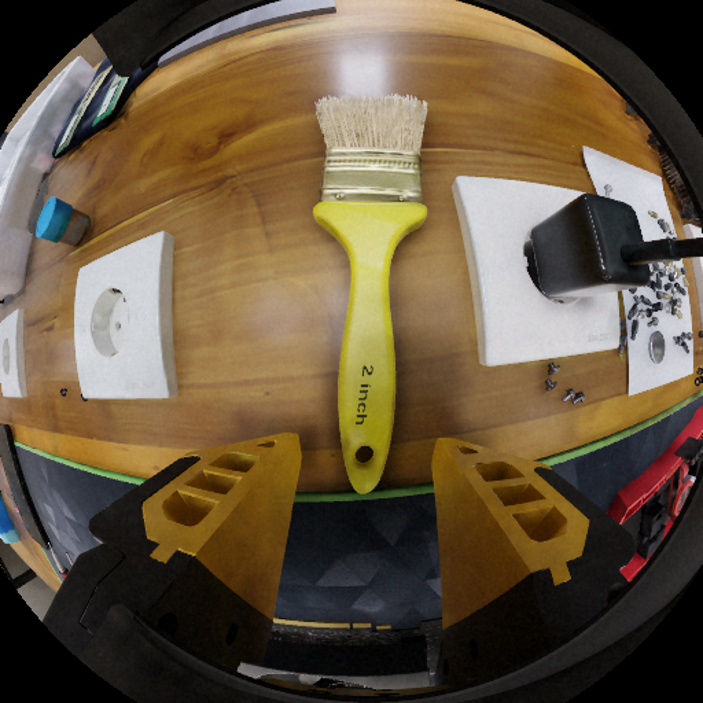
* **the black charger plug at (570, 264) vs the yellow paint brush at (367, 148) nearer:** The black charger plug
* **the white paper sheet at (641, 378) vs the spot at pixel (560, 249) nearer:** The spot at pixel (560, 249)
* **the spot at pixel (286, 67) vs the spot at pixel (565, 490) nearer:** The spot at pixel (565, 490)
* **range the white socket plate at (496, 209) to the white paper sheet at (641, 378):** 13.3 cm
* **sensor-to-white socket plate at (496, 209) distance:** 10.0 cm
* **distance from camera to the spot at pixel (374, 603):** 11.5 cm
